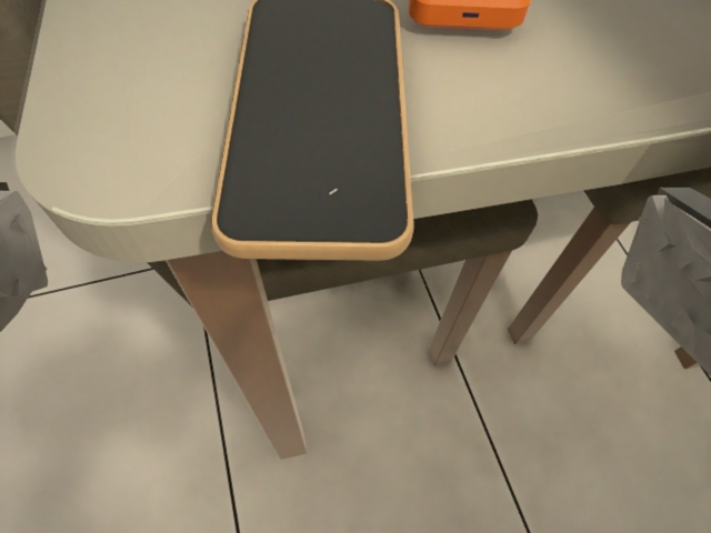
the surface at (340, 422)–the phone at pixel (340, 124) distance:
76.5 cm
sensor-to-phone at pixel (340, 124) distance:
21.1 cm
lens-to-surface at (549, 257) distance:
108.7 cm
